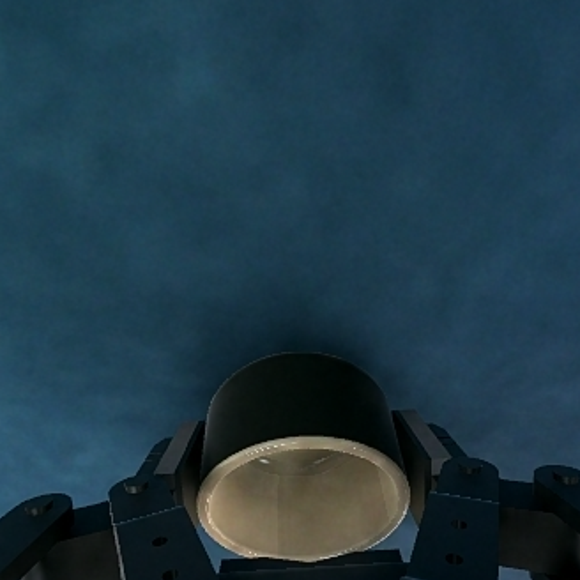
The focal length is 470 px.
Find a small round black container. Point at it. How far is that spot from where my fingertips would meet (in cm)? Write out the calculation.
Where the fingertips would meet: pixel (300, 447), depth ≈ 14.9 cm
Small round black container: pixel (312, 481), depth ≈ 16.3 cm
Forward = object depth - fingertip depth = 16.3 - 14.9 = 1.4 cm
Right of the fingertips ≈ 0.4 cm
Down from the fingertips ≈ 1.5 cm
Straight-line distance = sqrt(forward^2 + right^2 + down^2) = sqrt(1.4^2 + 0.4^2 + 1.5^2) = 2.1 cm
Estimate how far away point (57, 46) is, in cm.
9.8
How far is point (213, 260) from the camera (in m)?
0.128
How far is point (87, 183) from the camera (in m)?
0.114
